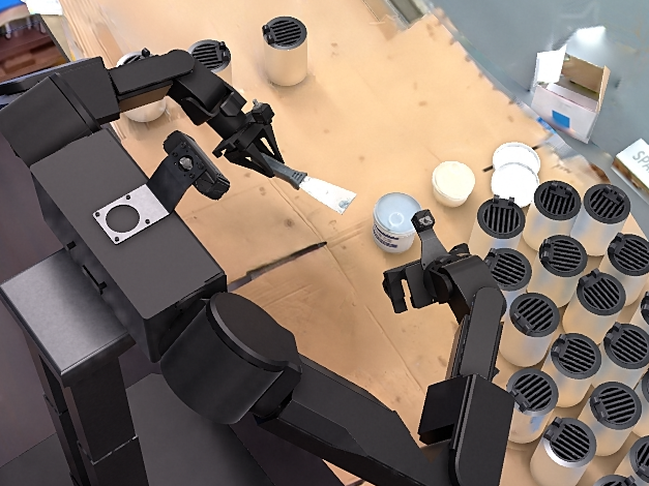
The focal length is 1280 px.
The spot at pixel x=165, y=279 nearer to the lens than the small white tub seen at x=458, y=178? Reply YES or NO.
YES

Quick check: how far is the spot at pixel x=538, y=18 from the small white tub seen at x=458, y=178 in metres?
0.54

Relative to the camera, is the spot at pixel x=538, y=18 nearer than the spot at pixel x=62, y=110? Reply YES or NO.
NO

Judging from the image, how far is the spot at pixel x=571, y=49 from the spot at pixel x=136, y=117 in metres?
0.89

